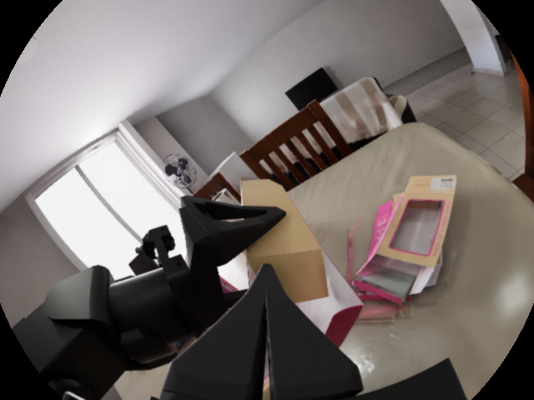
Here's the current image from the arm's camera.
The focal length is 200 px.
**Is the cardboard box seen at x=411, y=254 still farther away than 0.05 m along the line the tool tip is pointing? True or false?**
True

**how far to strafe and how far to raise or lower to aim at the surface at x=244, y=207
[metres] Round it.**
left 0.02, then up 0.01

**Need to align with the surface at x=314, y=305: what's my horizontal and vertical correction? [metres] Round it.**
right 0.04, then down 0.05

**Should you shift left or right to be lined up with the cardboard box seen at x=411, y=254?**
right

**By how much, and which way, is the surface at x=385, y=248 off to the side of the gripper? [metres] Round it.**
right 0.16

**So how far away from us is the surface at x=314, y=305 in this picture? [metres] Round it. Number only.**
0.13

